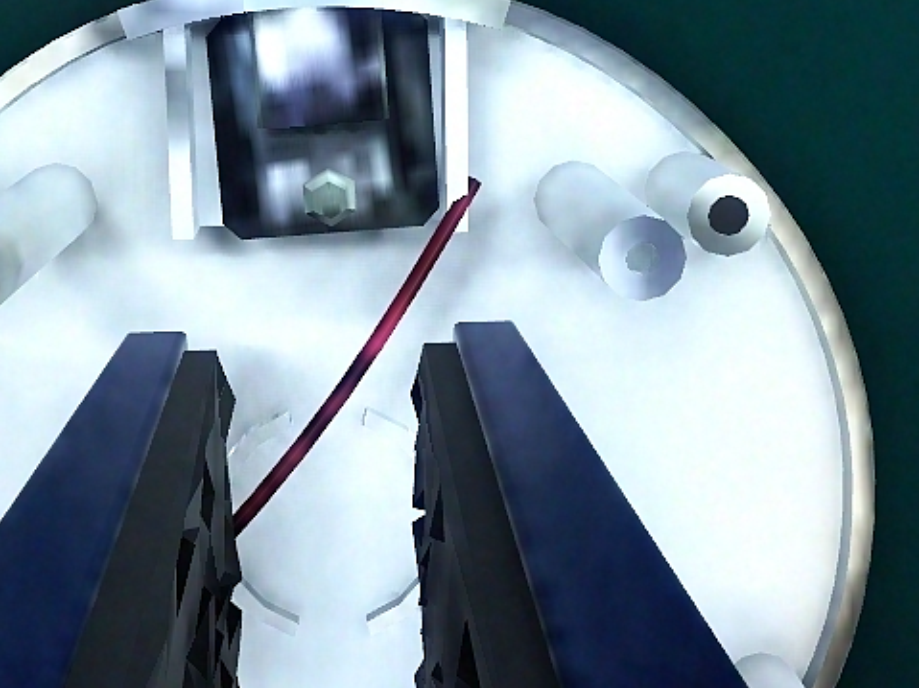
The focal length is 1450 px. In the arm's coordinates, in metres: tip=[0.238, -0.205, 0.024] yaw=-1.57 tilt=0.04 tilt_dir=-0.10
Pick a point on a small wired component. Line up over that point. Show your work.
Small wired component: at (298, 81)
Spot straight below the gripper: (327, 429)
Gap right in the image ≈ -0.001 m
Gap up in the image ≈ 0.028 m
Image right, in the arm's axes = (cos(yaw), sin(yaw)) = (cos(-1.57), sin(-1.57)) = (0.001, -1.000)
Image up, in the arm's axes = (-sin(yaw), cos(yaw)) = (1.000, 0.001)
Move = gap right · image right + gap up · image up = -0.001 · (0.001, -1.000) + 0.028 · (1.000, 0.001) = (0.028, 0.001) m
Goal = tip + move = (0.238, -0.205) + (0.028, 0.001) = (0.266, -0.204) m
Distance to move = √(0.028² + 0.001²) = 0.028 m
Already lined up (within 0.02 m)? 0.028 ≥ 0.02, so no
